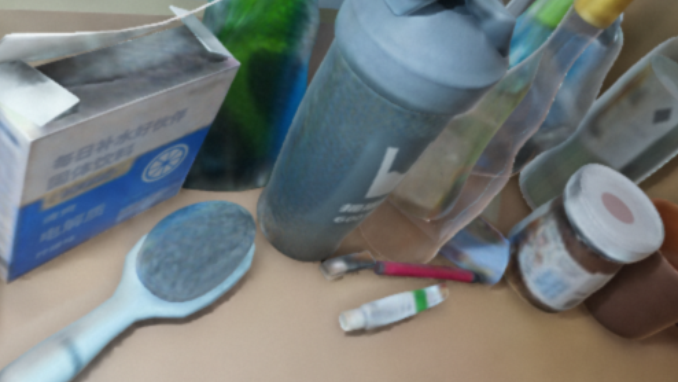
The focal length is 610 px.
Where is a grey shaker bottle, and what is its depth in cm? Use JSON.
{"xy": [413, 80], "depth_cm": 30.5}
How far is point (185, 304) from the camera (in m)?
0.370
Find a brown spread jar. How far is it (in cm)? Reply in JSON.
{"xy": [582, 228], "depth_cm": 46.2}
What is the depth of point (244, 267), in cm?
40.5
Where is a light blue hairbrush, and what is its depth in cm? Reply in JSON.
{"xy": [218, 245], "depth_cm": 37.9}
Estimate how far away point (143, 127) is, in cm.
32.0
